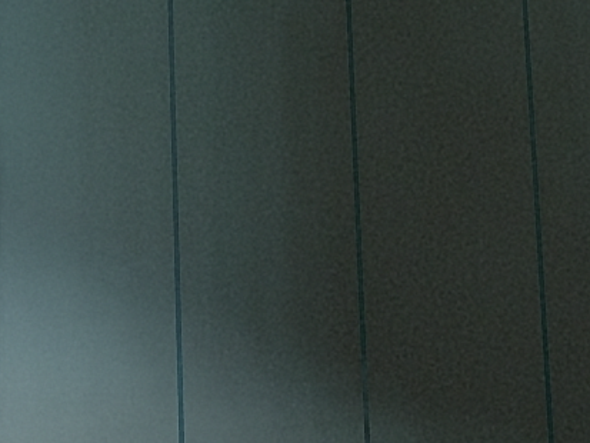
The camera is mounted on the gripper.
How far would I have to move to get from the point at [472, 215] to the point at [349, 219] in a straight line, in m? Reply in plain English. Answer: The real-world distance between the point at [472, 215] and the point at [349, 219] is approximately 0.007 meters.
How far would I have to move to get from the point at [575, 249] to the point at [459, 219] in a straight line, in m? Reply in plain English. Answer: The real-world distance between the point at [575, 249] and the point at [459, 219] is approximately 0.007 meters.
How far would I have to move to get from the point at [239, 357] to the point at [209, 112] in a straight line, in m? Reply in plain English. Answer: The real-world distance between the point at [239, 357] and the point at [209, 112] is approximately 0.014 meters.
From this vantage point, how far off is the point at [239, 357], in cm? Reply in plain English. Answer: In camera coordinates, the point at [239, 357] has a depth of 7.0 centimeters.
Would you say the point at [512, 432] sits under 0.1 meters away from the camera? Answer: Yes.
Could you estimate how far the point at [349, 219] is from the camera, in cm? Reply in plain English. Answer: Relative to the camera, the point at [349, 219] sits at a depth of 7.1 centimeters.
